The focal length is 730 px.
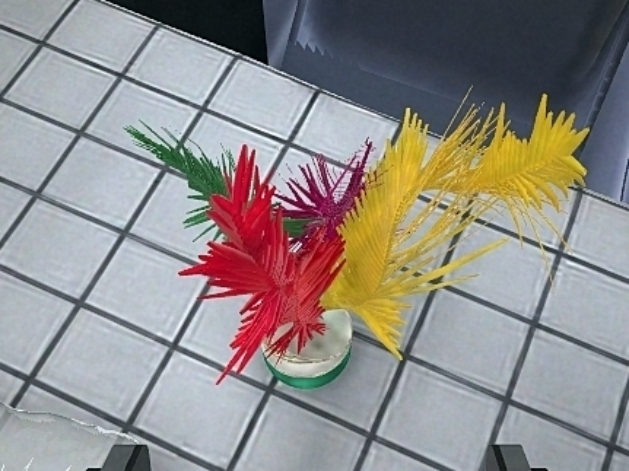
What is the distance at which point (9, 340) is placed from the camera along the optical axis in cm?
32.2

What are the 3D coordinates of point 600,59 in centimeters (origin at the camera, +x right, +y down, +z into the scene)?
(21.0, -13.0, 53.0)

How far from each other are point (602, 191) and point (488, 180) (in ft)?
2.104

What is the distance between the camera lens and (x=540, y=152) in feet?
0.516

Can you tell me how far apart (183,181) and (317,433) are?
137 millimetres

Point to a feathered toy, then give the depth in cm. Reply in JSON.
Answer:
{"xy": [301, 340], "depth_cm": 27.0}

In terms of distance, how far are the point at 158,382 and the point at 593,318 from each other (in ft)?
0.642

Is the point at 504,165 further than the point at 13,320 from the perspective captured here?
No

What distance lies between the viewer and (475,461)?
0.300 metres

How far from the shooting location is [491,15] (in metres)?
0.490

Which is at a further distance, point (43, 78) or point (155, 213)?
point (43, 78)

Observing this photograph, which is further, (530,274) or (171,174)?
(171,174)

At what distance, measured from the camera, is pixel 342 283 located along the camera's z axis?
0.239 metres

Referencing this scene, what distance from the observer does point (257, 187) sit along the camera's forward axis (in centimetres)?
14.4

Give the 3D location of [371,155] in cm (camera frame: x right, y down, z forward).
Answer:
(2.8, -4.0, 36.2)

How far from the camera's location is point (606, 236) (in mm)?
343

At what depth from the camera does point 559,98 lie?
540mm

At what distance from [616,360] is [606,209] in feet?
0.249
